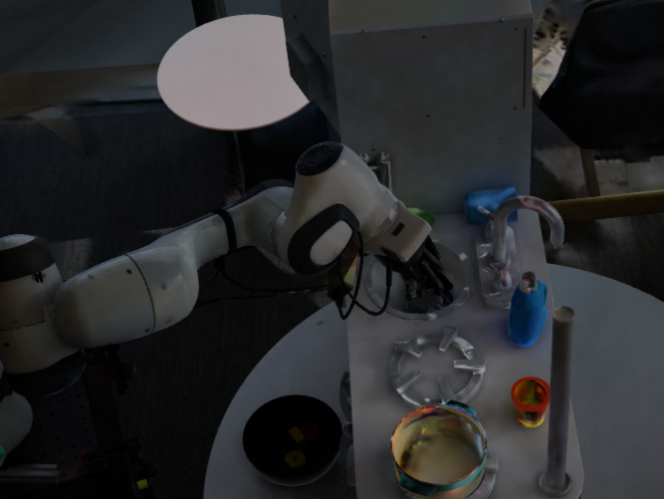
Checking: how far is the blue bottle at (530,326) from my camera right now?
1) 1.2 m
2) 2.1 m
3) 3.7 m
2) 2.1 m

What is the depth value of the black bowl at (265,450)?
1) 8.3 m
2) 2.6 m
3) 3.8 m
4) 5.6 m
2) 2.6 m

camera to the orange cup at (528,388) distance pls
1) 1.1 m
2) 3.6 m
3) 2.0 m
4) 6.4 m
3) 2.0 m

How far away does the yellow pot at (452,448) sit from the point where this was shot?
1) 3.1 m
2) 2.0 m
2) 2.0 m

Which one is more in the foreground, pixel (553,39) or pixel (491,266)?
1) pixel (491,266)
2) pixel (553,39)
1) pixel (491,266)

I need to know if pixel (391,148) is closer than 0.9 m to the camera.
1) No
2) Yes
1) No

